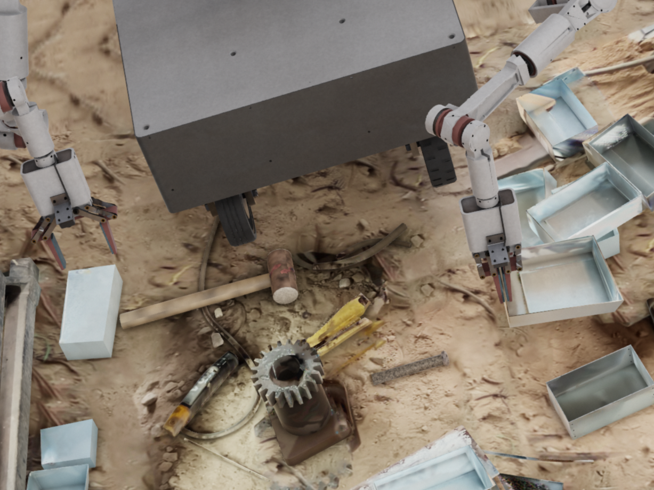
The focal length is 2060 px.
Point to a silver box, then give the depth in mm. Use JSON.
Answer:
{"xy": [589, 210], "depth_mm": 3486}

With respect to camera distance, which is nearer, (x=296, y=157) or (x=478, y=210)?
(x=478, y=210)

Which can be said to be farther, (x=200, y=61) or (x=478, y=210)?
(x=200, y=61)

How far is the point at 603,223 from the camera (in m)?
3.42

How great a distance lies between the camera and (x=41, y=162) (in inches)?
124.34

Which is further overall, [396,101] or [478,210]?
[396,101]

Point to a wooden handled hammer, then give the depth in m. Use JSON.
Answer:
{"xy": [282, 282], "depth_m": 3.540}

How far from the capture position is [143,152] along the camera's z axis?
3.36 meters

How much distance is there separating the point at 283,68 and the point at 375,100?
0.16 metres

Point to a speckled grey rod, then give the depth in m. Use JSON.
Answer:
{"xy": [427, 364], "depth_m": 3.397}

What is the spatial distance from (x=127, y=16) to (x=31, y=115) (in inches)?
18.28

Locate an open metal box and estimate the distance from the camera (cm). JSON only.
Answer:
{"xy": [599, 381], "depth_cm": 331.5}

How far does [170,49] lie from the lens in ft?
11.30

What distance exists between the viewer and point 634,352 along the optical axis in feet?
10.76

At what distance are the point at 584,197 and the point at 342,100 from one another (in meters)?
0.47

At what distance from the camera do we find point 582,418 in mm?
3224

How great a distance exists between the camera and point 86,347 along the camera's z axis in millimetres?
3553

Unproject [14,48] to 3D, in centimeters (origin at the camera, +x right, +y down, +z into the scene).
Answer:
(-51.1, -32.2, 336.9)

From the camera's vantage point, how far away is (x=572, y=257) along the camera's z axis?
3.32 m

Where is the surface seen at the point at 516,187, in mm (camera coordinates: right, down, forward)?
(330, -100, 3594)

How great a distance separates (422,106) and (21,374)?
31.61 inches
